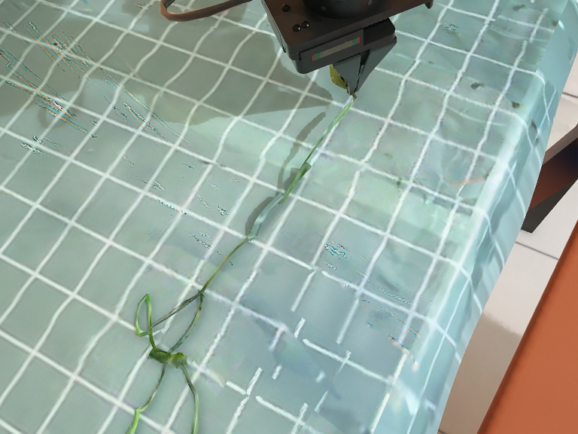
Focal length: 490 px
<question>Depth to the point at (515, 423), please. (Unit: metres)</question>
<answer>0.470 meters</answer>
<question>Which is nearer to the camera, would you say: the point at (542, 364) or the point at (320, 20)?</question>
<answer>The point at (320, 20)</answer>
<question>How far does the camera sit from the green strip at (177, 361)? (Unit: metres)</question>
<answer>0.348 meters</answer>
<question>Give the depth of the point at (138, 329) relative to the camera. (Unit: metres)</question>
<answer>0.363 meters</answer>
